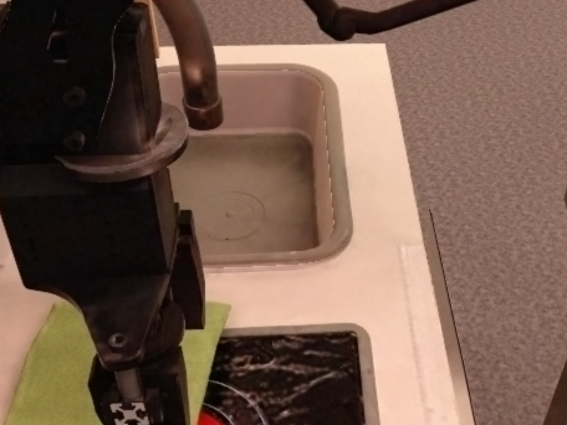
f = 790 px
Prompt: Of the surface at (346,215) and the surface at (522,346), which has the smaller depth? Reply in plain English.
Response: Checking the surface at (346,215) against the surface at (522,346), the one with less depth is the surface at (346,215).

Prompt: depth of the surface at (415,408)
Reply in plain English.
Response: The surface at (415,408) has a depth from the camera of 430 mm.

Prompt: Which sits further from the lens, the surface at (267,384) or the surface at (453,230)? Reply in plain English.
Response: Comparing the surface at (267,384) and the surface at (453,230), the more distant object is the surface at (453,230).

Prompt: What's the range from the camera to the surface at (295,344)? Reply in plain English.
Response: From where the picture was taken, the surface at (295,344) is about 461 mm away.

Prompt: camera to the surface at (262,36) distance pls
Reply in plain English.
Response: As far as I can tell, the surface at (262,36) is 1991 mm from the camera.

